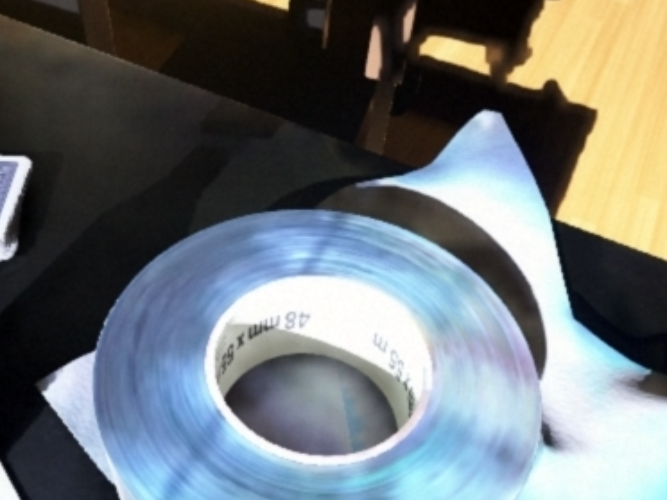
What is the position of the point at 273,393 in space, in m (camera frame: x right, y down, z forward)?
(-0.025, 0.060, 0.273)

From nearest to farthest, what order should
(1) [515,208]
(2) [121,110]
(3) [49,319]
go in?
(3) [49,319]
(1) [515,208]
(2) [121,110]

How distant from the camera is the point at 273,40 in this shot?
1540mm

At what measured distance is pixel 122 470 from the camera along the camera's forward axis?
0.633 ft

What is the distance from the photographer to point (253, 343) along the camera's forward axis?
0.878 feet

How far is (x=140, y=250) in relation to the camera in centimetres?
32.4

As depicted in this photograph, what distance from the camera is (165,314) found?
0.237 metres

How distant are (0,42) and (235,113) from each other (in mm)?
169

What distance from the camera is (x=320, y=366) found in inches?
11.22

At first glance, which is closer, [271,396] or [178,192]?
[271,396]

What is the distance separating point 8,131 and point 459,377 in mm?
292

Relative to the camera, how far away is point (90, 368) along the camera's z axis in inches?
10.47

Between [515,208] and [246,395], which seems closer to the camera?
[246,395]

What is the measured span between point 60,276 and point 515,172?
23.5 cm

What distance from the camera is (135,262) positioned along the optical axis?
0.318m

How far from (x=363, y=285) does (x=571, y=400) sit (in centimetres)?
9.3

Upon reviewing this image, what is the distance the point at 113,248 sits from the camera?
12.73 inches

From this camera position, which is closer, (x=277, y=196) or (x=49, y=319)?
(x=49, y=319)

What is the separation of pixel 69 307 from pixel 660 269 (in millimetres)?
291

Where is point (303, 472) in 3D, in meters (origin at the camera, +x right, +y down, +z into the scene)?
(-0.009, 0.068, 0.200)

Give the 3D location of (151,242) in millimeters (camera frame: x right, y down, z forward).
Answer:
(-90, -3, 329)

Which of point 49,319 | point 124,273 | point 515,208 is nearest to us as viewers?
point 49,319
